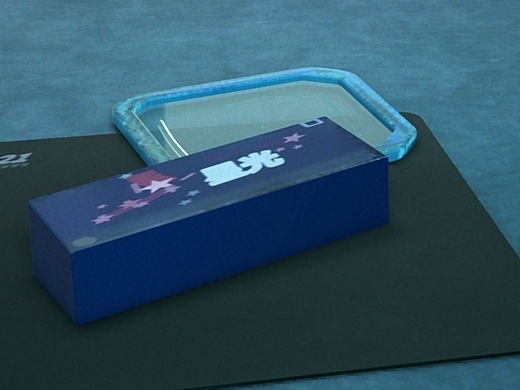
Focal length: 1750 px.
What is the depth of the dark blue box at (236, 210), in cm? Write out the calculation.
Actual span ≈ 17.2 cm
Endpoints: (33, 268), (388, 167)
Span in the image = √((388 − 33)² + (268 − 167)²) = 369 px
Distance from the camera = focal length × actual span / span in the image = 1750 × 17.2 / 369 = 81.6 cm
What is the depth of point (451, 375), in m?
0.71
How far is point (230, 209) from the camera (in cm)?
76.8
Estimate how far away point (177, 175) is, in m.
0.79
